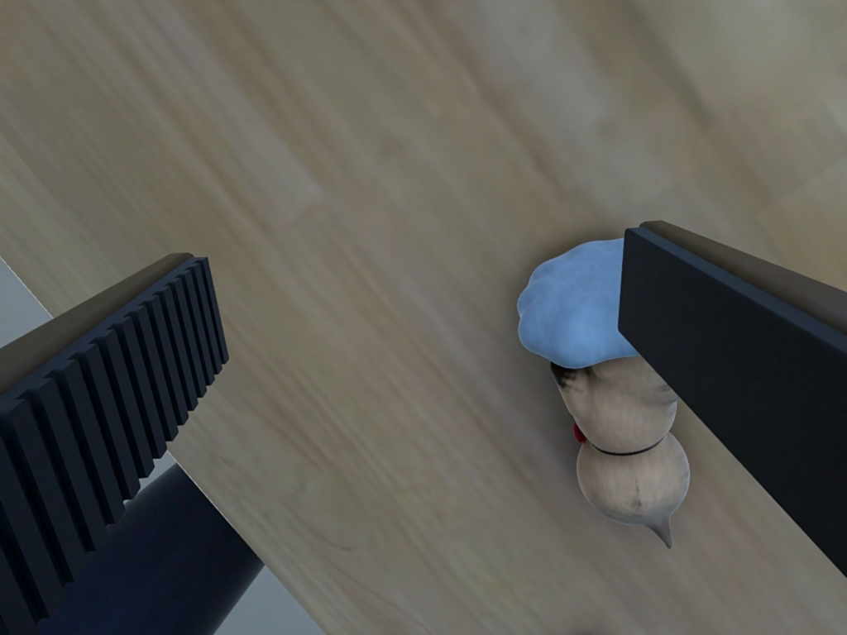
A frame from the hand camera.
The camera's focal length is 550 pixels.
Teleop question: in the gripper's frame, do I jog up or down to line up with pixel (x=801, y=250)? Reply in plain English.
Move down.
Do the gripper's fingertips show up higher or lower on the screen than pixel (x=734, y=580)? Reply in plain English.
In the photo, the gripper's fingertips appear higher than pixel (x=734, y=580).
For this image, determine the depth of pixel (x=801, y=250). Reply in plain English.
I'd estimate 8.6 in.
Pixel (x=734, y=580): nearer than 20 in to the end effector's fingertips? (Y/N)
Y
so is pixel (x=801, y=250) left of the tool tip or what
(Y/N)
N
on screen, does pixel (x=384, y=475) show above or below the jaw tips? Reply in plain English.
Pixel (x=384, y=475) appears below the jaw tips in the picture.
